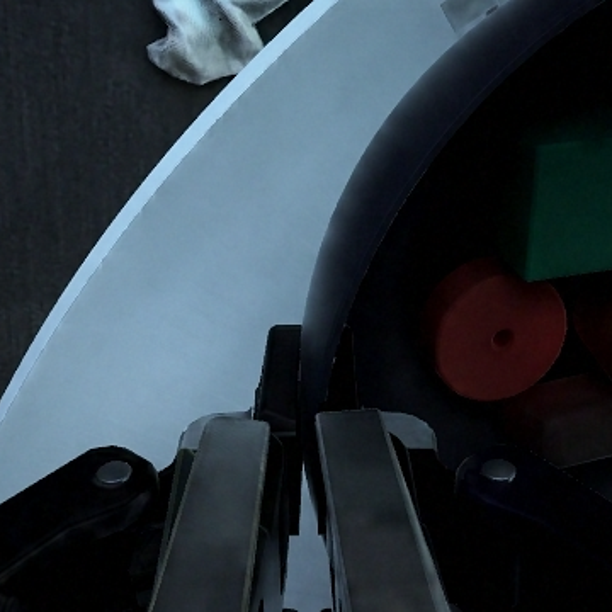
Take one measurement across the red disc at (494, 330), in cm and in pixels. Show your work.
Actual size: about 3.6 cm
Edges: (442, 278), (541, 377)
Size in pixels = sqrt((541 - 442)^2 + (377 - 278)^2) = 140 px
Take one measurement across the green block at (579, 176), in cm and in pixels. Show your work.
Actual size: about 3.8 cm
Edges: (573, 105), (589, 271)
Size in pixels = sqrt((589 - 573)^2 + (271 - 105)^2) = 167 px
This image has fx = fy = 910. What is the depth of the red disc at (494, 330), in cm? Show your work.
Depth = focal length * actual size / size in pixels = 910 * 3.6 / 140 = 23.4 cm
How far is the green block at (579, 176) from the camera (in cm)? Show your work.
Depth = focal length * actual size / size in pixels = 910 * 3.8 / 167 = 20.7 cm
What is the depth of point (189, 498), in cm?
11.3
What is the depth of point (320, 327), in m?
0.15
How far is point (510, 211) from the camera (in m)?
0.20
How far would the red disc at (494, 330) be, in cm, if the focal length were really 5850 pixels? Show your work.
Depth = focal length * actual size / size in pixels = 5850 * 3.6 / 140 = 150.4 cm
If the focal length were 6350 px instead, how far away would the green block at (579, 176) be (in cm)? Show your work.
Depth = focal length * actual size / size in pixels = 6350 * 3.8 / 167 = 144.5 cm
